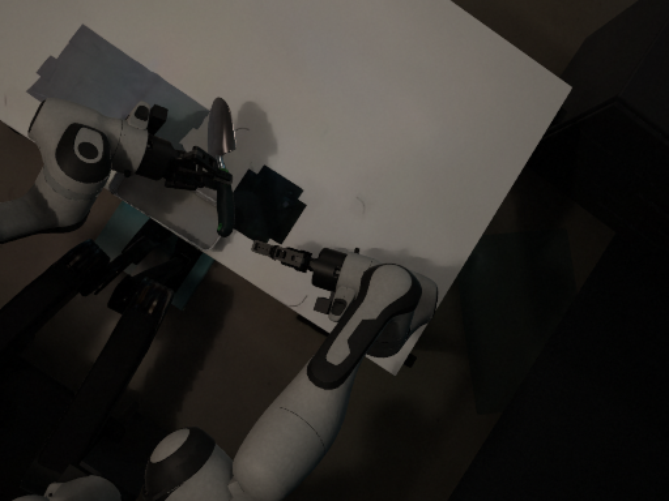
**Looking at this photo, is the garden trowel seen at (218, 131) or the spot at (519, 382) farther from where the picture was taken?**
The spot at (519, 382).

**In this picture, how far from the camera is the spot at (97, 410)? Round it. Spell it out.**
One hundred sixty-two centimetres.

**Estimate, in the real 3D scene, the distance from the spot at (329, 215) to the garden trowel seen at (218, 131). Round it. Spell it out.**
Thirty-three centimetres.

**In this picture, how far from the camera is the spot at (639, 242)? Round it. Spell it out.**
Two hundred thirty-five centimetres.

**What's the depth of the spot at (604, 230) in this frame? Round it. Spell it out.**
Two hundred forty-four centimetres.

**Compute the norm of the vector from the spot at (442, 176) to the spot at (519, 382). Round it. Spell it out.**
One hundred six centimetres.

